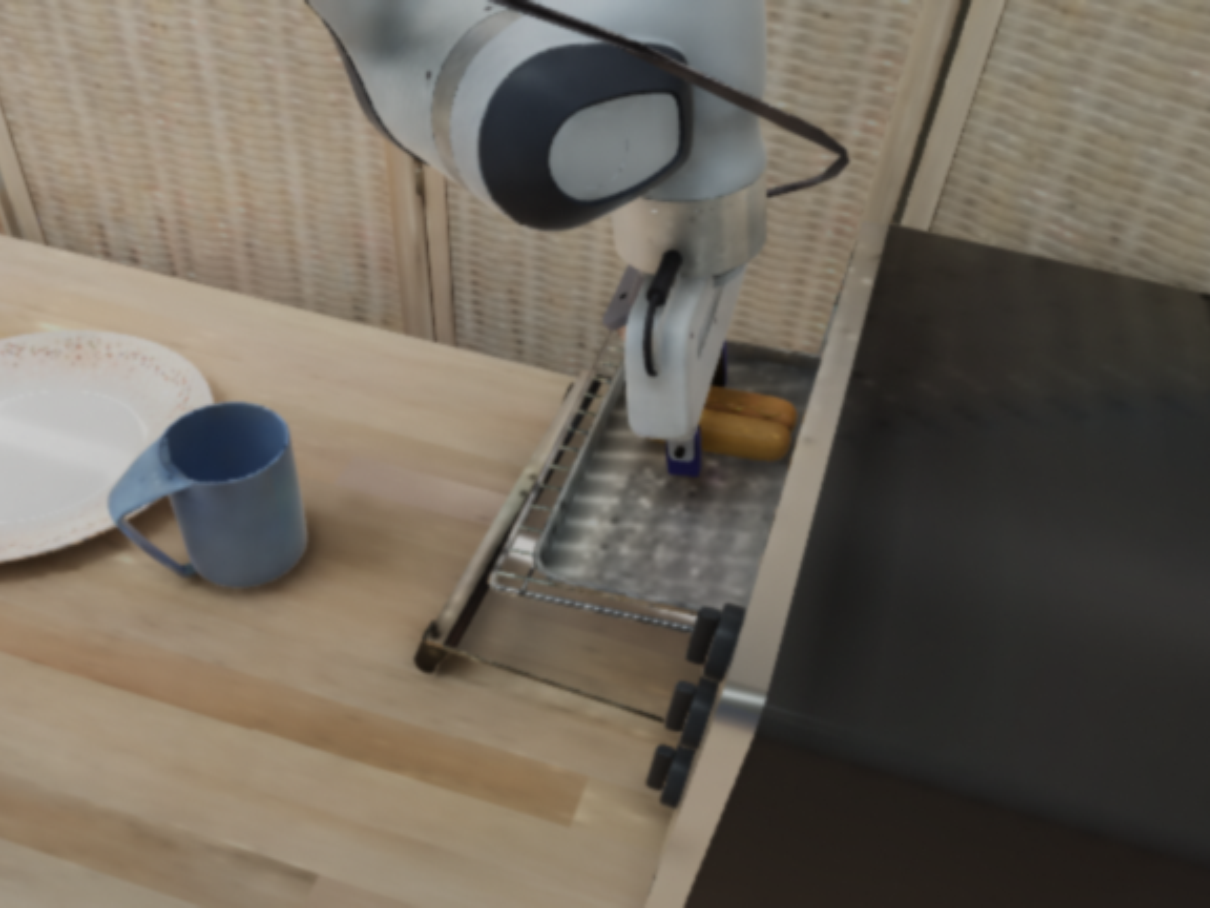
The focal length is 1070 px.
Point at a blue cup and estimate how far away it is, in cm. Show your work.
Position in the image: (204, 461)
Edge pixels: (188, 412), (219, 583)
Apparent size = √((219 - 188)² + (583 - 412)²) = 174 px
Real size ≈ 11.4 cm
Distance = focal length · real size / apparent size = 1070 · 11.4 / 174 = 70.1 cm
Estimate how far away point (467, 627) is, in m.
0.660
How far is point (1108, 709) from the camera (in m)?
0.438
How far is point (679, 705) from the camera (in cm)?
52.3
